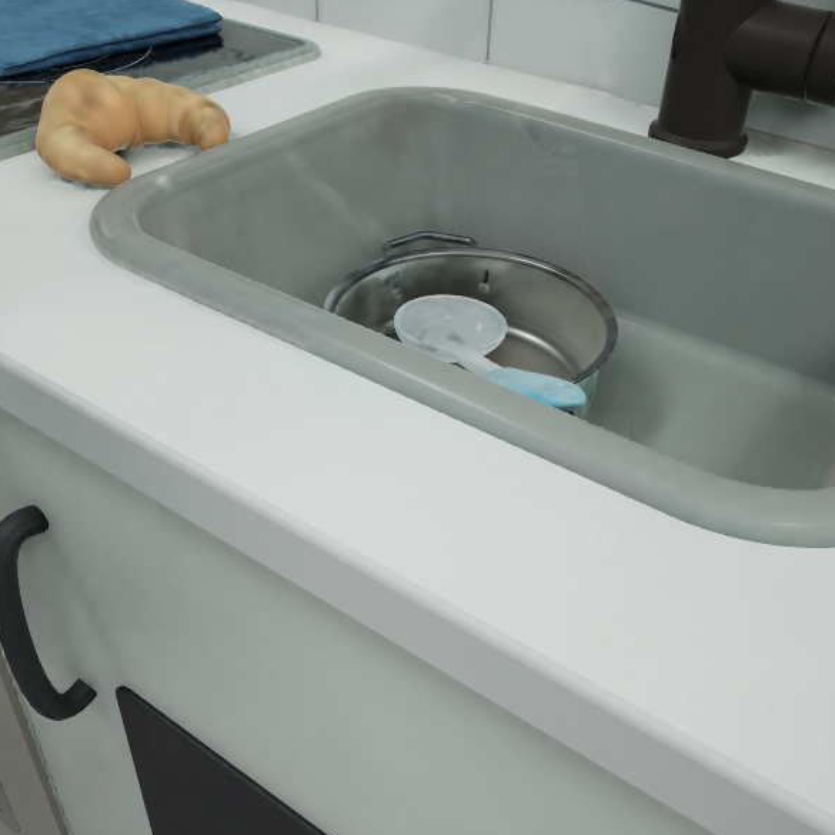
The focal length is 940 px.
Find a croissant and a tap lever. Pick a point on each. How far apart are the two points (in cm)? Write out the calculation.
Croissant: pixel (84, 150), depth ≈ 29.4 cm
Tap lever: pixel (830, 60), depth ≈ 30.3 cm
Gap in the image plane ≈ 24.0 cm
Depth gap = 30.3 - 29.4 = 0.9 cm
Distance = sqrt(gap in the image plane^2 + depth gap^2) = sqrt(24.0^2 + 0.9^2) = 24.0 cm
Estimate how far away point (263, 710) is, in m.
0.25
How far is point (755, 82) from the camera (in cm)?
32.3
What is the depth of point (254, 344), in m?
0.23
